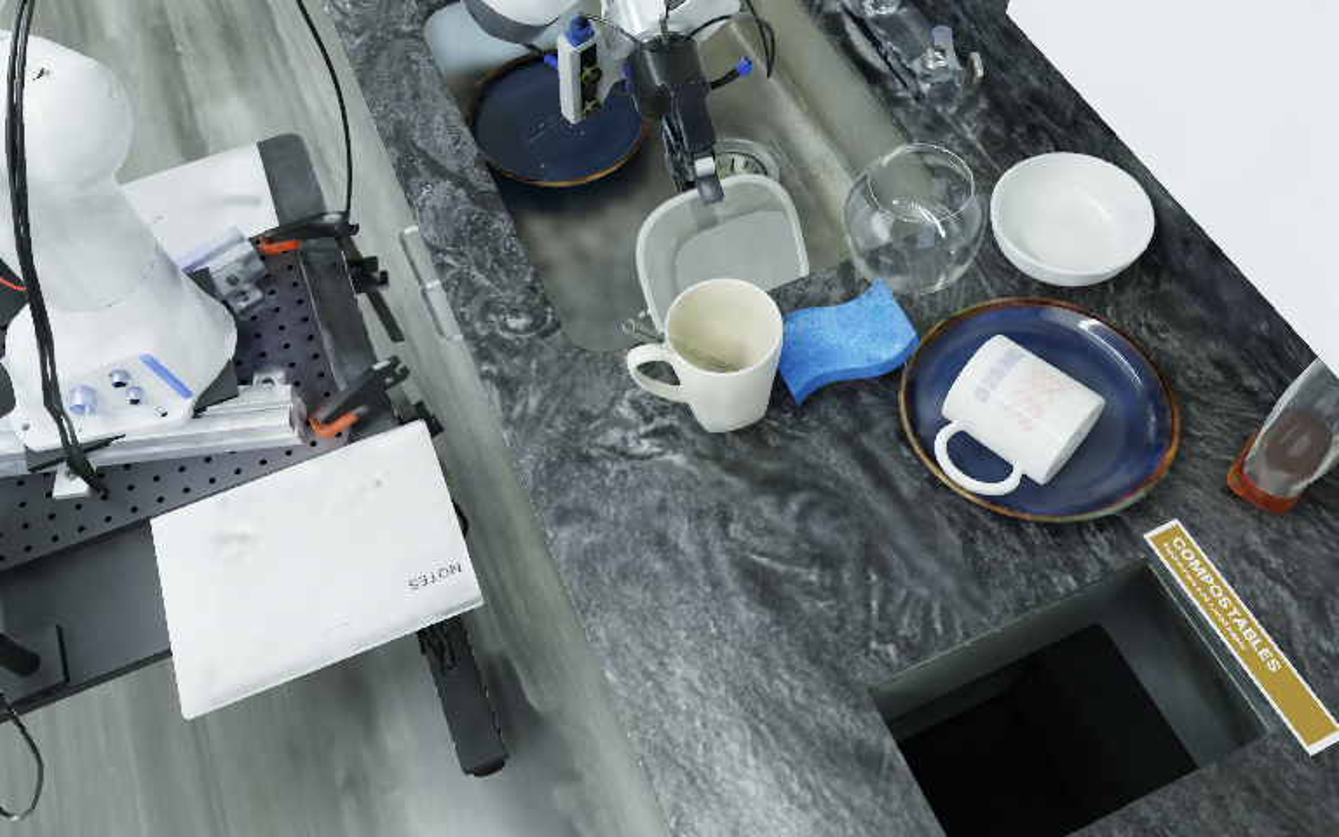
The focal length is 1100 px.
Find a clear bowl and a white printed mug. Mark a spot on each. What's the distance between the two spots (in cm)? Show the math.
Clear bowl: pixel (933, 204), depth ≈ 102.2 cm
White printed mug: pixel (1003, 391), depth ≈ 84.0 cm
Difference across the image ≈ 17.9 cm
Depth difference = 102.2 − 84.0 = 18.2 cm
Total distance = √(difference across the image² + depth difference²) = √(17.9² + 18.2²) = 25.5 cm
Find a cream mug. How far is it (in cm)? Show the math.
Position in the image: (740, 321)
Edge pixels: (684, 402), (760, 289)
Apparent size = √((760 − 684)² + (402 − 289)²) = 136 px
Real size ≈ 11.7 cm
Distance = focal length × real size / apparent size = 1100 × 11.7 / 136 = 94.6 cm
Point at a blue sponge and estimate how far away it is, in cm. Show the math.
Position in the image: (813, 342)
Edge pixels: (829, 307), (858, 378)
Apparent size = √((858 − 829)² + (378 − 307)²) = 77 px
Real size ≈ 6.8 cm
Distance = focal length × real size / apparent size = 1100 × 6.8 / 77 = 97.1 cm
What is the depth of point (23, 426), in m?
1.051
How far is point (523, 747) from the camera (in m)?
1.672
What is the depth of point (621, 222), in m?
1.250
